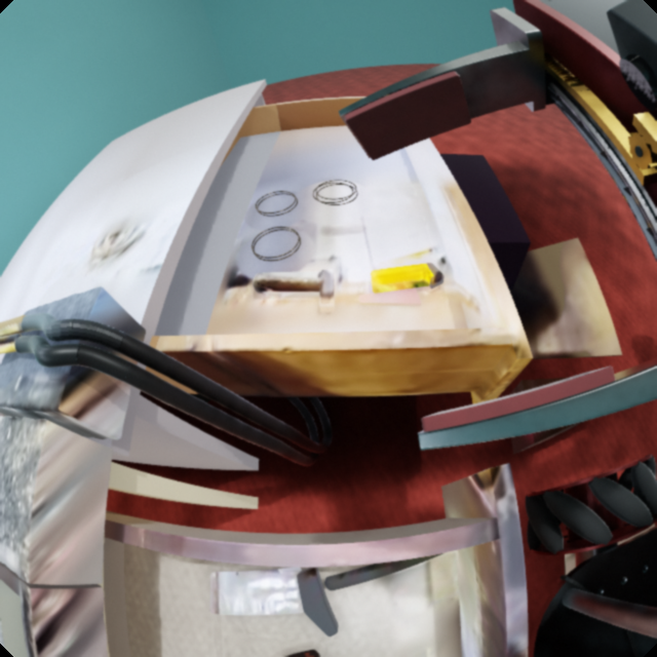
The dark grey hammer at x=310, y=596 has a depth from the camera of 18.4 cm.
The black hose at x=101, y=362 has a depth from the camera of 13.1 cm.
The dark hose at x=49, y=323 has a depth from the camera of 12.4 cm.
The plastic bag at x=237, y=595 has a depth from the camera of 19.8 cm.
